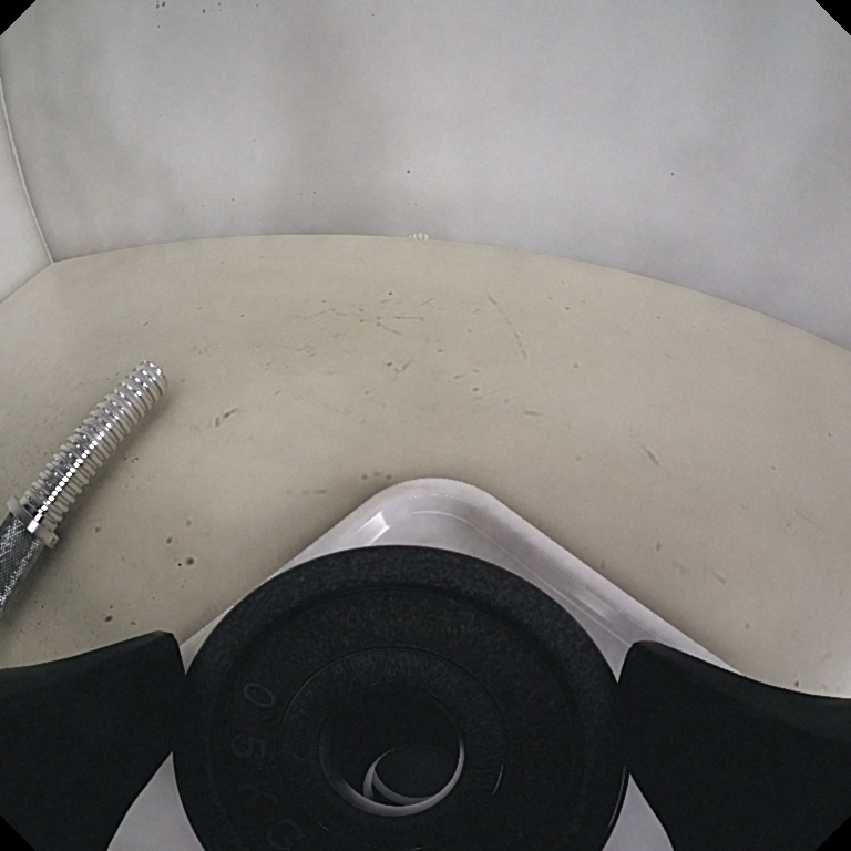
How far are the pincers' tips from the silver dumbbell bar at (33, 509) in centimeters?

19.0 cm

